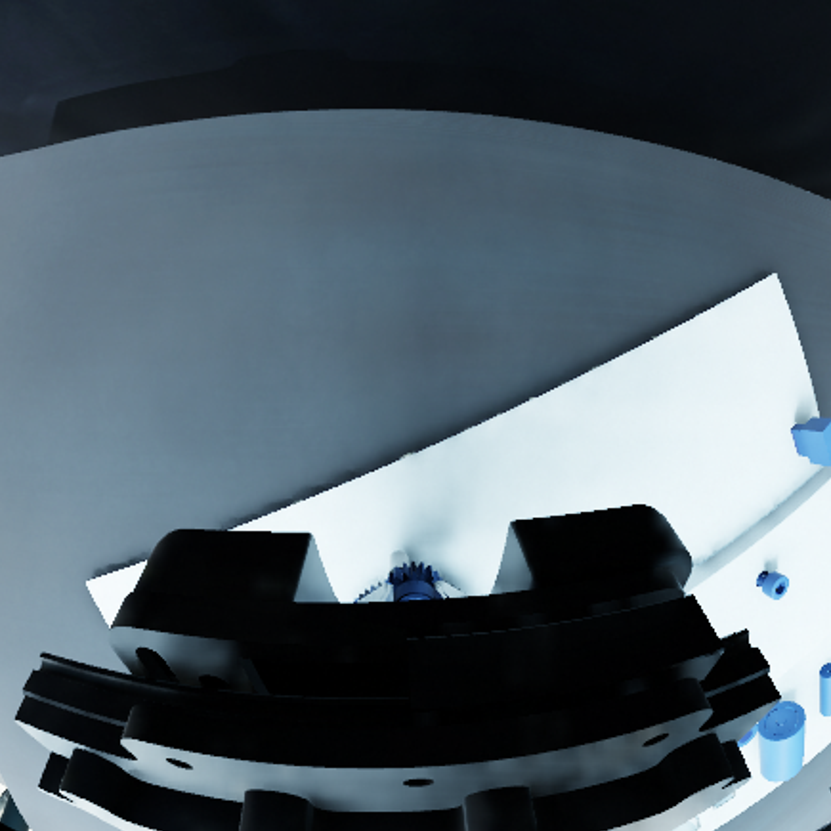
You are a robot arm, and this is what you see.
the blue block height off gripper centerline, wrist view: up 3.3cm
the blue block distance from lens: 16.7cm
